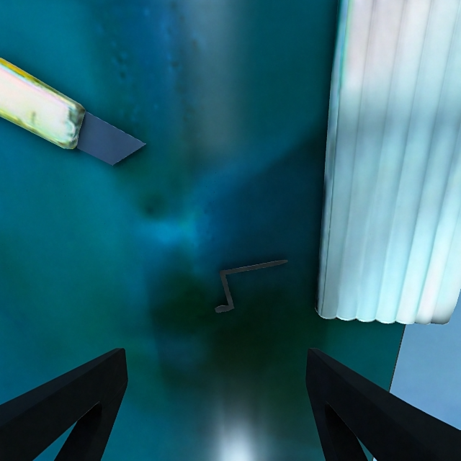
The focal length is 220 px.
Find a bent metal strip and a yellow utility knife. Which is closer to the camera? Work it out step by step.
Bent metal strip: at (227, 293), depth ≈ 14.4 cm
Yellow utility knife: at (43, 103), depth ≈ 10.4 cm
Depths: 10.4 < 14.4
Closer: yellow utility knife
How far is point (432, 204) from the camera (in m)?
0.11
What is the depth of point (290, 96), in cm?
11.1
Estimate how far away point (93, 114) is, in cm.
11.3
